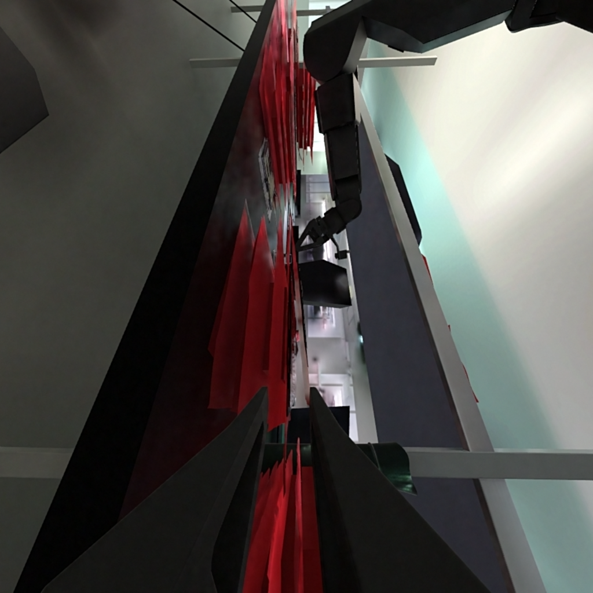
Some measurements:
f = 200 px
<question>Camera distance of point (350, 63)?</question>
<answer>0.407 m</answer>
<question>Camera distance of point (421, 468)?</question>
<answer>0.374 m</answer>
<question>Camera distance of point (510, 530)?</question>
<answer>0.335 m</answer>
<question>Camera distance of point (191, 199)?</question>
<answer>0.193 m</answer>
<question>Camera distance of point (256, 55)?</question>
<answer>0.390 m</answer>
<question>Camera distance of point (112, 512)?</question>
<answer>0.092 m</answer>
